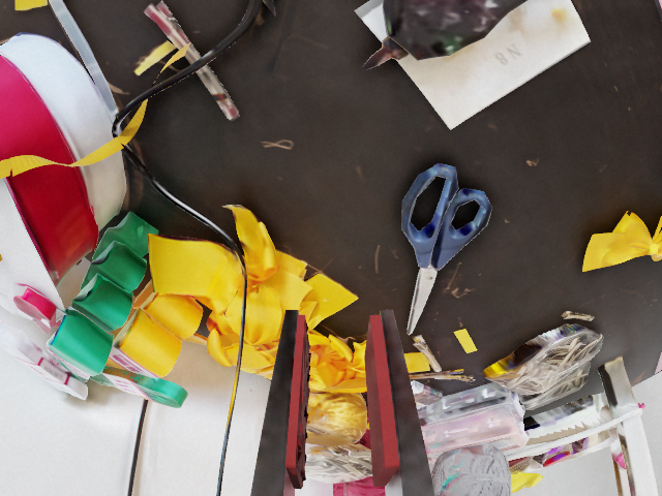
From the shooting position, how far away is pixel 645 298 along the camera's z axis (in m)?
0.218

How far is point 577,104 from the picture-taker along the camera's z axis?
13.0cm

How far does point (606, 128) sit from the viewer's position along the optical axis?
134 mm

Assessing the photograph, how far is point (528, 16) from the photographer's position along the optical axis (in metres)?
0.106

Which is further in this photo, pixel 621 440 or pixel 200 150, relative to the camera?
pixel 621 440

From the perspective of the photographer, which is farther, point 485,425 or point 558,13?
point 485,425

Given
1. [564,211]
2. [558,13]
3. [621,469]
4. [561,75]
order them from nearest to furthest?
[558,13] → [561,75] → [564,211] → [621,469]

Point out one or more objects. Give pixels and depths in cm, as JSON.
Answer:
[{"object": "thin pinkish stick", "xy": [168, 26], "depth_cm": 12.1}, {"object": "yellow ribbon skein", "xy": [147, 348], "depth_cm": 17.9}]

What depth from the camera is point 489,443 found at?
296 mm

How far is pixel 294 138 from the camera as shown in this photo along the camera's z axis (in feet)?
0.547

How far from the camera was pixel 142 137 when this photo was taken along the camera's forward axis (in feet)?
0.560

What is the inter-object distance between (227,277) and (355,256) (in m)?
0.086

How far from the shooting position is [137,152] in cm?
17.7

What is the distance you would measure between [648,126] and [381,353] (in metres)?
0.213

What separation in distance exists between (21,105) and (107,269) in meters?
0.117

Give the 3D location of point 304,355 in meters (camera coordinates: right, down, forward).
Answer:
(-0.007, 0.027, 0.078)

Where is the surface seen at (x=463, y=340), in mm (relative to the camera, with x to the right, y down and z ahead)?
(119, 83, 271)

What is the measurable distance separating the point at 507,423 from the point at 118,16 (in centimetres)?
46.2
